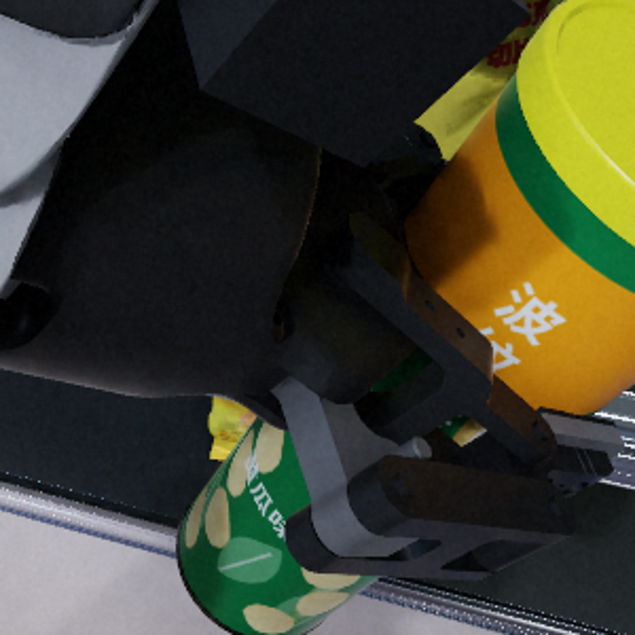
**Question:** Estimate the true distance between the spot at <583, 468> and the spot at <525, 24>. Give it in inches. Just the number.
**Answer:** 12.5

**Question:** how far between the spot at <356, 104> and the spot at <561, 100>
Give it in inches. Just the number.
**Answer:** 3.3

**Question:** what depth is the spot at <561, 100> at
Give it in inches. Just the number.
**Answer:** 7.2

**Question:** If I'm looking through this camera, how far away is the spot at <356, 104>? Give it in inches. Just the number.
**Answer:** 4.3

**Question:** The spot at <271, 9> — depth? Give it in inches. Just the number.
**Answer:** 3.8

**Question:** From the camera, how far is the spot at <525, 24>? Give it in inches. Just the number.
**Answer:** 19.1

